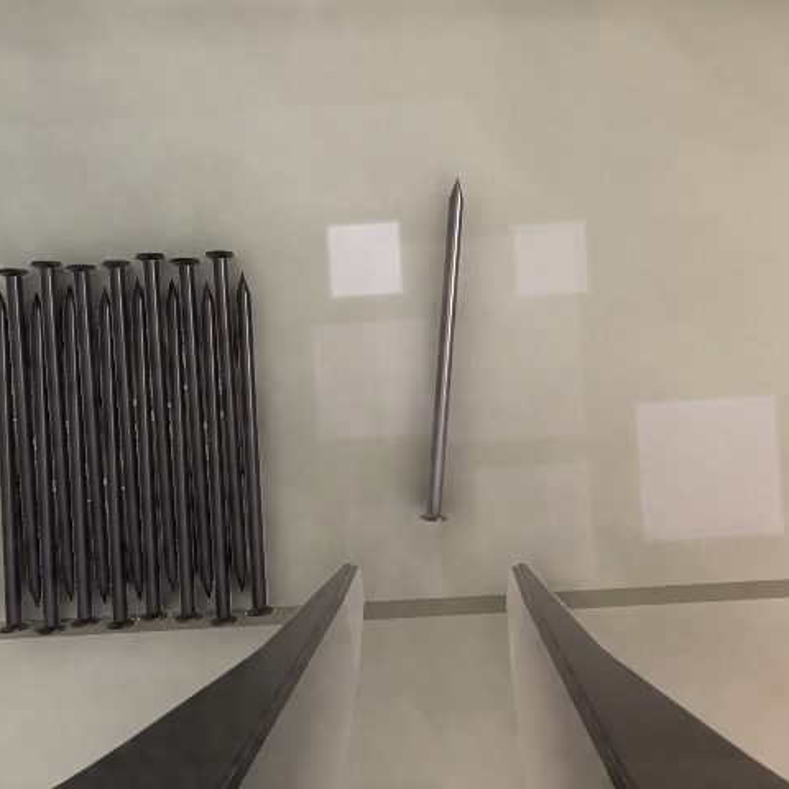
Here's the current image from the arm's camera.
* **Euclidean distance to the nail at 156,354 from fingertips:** 80 mm
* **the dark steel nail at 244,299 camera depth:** 154 mm
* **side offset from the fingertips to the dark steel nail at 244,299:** left by 42 mm
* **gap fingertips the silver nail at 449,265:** 67 mm
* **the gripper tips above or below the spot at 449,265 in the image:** below
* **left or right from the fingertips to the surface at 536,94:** right
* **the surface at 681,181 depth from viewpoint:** 155 mm
